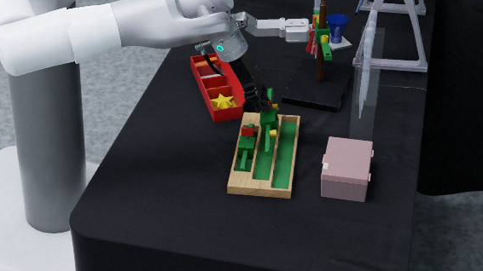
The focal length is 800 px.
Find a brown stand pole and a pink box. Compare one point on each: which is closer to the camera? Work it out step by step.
Brown stand pole: pixel (320, 77), depth ≈ 173.0 cm
Pink box: pixel (354, 160), depth ≈ 145.4 cm
Depths: 145.4 < 173.0
Closer: pink box
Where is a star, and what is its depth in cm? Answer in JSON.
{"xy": [220, 104], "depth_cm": 167.2}
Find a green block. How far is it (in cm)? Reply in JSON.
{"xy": [248, 143], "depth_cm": 154.4}
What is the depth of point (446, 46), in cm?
224.0
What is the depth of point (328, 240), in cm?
136.5
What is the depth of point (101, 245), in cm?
139.7
